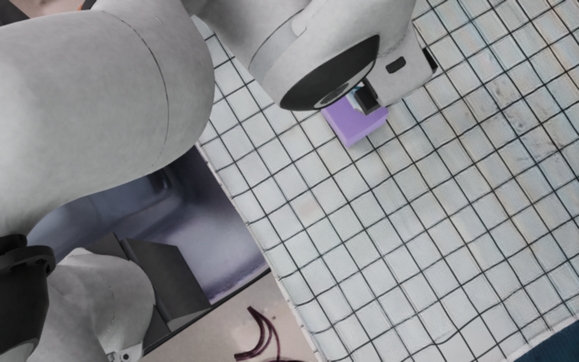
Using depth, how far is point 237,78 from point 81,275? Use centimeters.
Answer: 39.1
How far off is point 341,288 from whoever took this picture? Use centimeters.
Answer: 100.1
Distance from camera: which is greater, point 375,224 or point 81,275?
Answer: point 375,224
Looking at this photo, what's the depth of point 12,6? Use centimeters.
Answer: 122.7
